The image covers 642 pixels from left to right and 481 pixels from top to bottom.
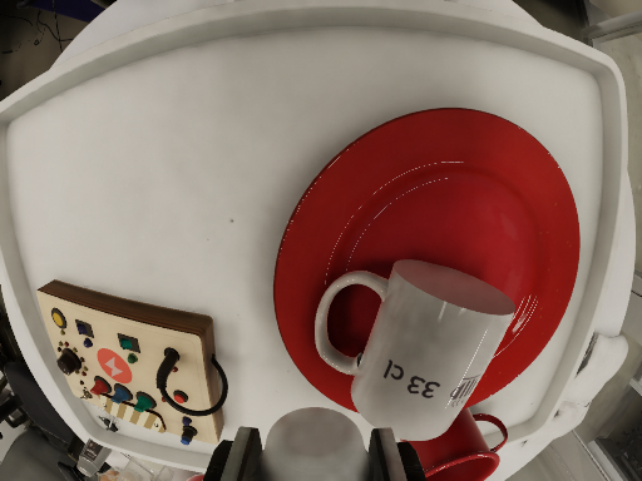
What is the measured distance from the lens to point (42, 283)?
8.36 inches

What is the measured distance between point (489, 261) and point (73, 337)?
1.237ft

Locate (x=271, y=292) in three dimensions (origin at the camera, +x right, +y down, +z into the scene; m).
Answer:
(-0.037, 0.038, 0.210)

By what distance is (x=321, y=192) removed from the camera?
17.0cm

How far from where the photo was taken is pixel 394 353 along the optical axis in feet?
0.483

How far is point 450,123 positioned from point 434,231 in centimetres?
7.6

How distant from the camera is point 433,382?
13.4 centimetres

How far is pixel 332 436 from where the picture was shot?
0.230 ft

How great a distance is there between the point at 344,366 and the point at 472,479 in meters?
0.206

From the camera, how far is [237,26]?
0.485 feet

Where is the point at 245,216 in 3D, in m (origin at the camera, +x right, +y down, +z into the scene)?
(-0.052, -0.017, 0.195)

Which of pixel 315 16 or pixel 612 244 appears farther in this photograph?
pixel 612 244

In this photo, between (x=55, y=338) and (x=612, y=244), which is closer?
(x=612, y=244)

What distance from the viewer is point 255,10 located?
0.134 m

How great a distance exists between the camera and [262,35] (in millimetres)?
162

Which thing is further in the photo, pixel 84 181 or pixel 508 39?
pixel 84 181

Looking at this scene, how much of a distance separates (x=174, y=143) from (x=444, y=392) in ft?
0.769

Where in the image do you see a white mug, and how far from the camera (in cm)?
[454, 343], 12.8 cm
